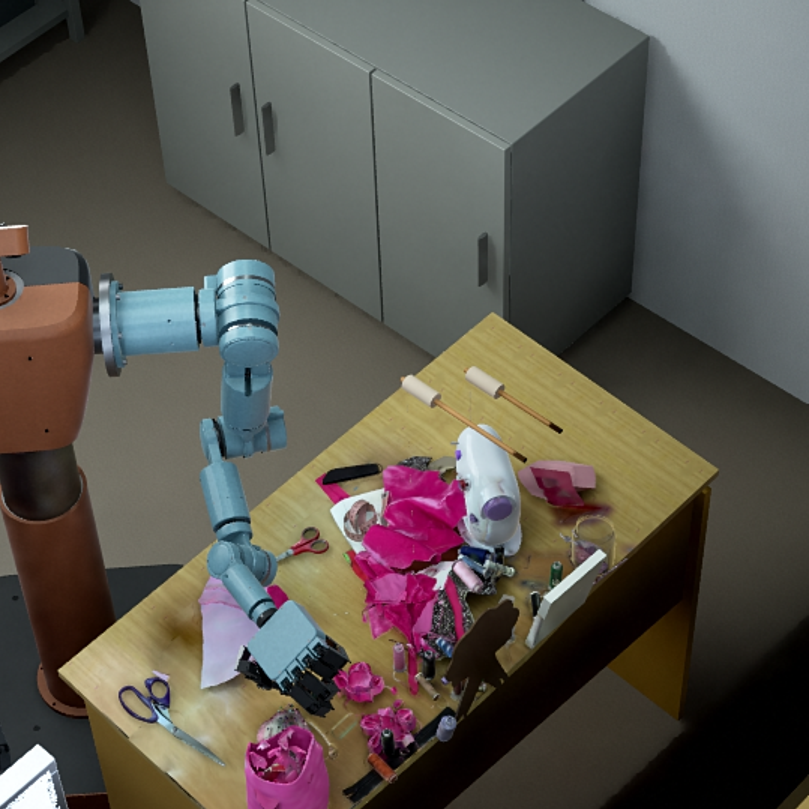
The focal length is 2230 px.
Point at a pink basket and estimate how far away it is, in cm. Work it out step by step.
Position in the image: (293, 799)
Opposite edges: (246, 787), (328, 782)
Span in pixels = sqrt((328 - 246)^2 + (787 - 782)^2) = 82 px
Physical span ≈ 13.2 cm
Depth = focal length * physical span / span in pixels = 2230 * 13.2 / 82 = 359.0 cm
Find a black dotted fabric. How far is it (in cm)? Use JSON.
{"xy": [442, 610], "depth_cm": 373.4}
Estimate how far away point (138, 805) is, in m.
3.964
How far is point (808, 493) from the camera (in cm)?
479.3
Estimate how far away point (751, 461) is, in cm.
486.3
